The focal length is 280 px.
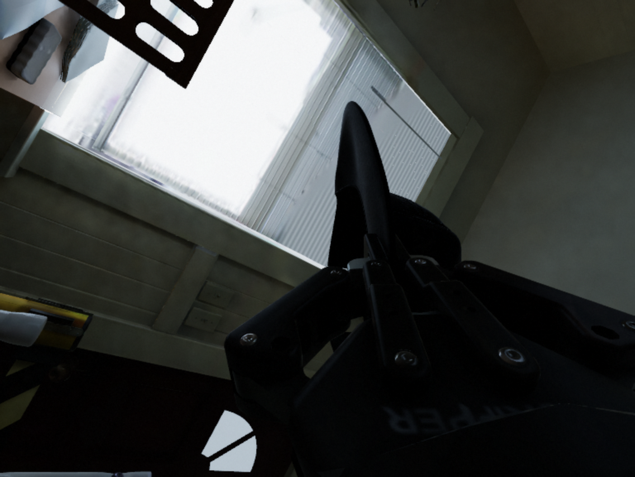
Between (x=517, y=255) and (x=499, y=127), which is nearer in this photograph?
(x=517, y=255)

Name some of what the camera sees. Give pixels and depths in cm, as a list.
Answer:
- brown game rack [123,30]: 30.3 cm
- grey whiteboard eraser [38,40]: 46.8 cm

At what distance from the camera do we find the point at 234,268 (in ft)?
3.50

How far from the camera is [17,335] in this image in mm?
171

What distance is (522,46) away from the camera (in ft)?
4.96

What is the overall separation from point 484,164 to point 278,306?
1.80 meters

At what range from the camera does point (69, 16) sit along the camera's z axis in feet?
1.79

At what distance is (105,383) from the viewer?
37.92 inches

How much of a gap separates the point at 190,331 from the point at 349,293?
1087mm

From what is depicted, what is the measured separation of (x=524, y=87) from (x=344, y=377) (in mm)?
2091

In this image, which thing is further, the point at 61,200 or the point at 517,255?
the point at 517,255

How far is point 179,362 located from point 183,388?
14.3 centimetres

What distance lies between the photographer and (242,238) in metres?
1.04

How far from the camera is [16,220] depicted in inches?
30.47

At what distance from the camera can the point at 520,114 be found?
5.307 ft

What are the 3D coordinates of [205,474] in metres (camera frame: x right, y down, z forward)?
(-0.473, 0.997, 1.203)

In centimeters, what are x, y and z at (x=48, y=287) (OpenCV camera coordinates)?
(-78.7, 14.4, 83.3)

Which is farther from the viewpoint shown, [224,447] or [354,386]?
[224,447]
